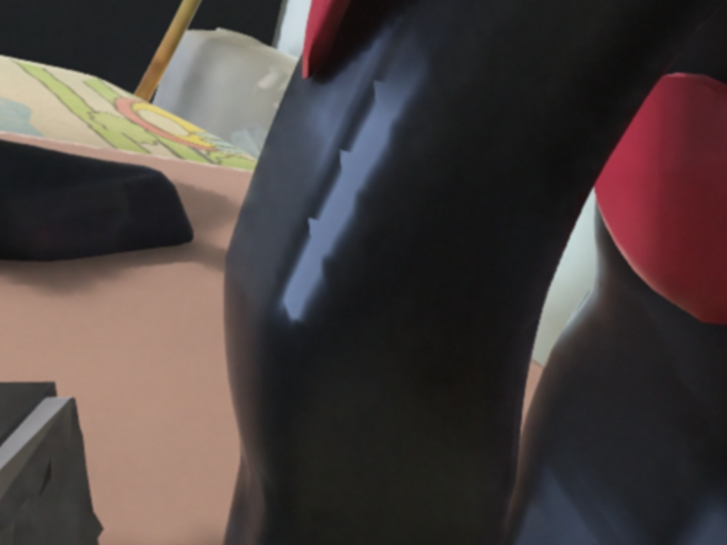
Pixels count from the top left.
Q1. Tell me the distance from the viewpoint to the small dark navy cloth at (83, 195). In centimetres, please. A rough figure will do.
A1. Roughly 33 centimetres

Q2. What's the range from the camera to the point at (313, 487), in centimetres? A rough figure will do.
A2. Roughly 7 centimetres

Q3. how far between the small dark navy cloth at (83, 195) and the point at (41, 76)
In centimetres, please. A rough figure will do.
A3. Roughly 40 centimetres

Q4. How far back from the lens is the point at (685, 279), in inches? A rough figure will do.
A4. Roughly 4 inches

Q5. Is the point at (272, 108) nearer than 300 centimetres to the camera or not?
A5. Yes

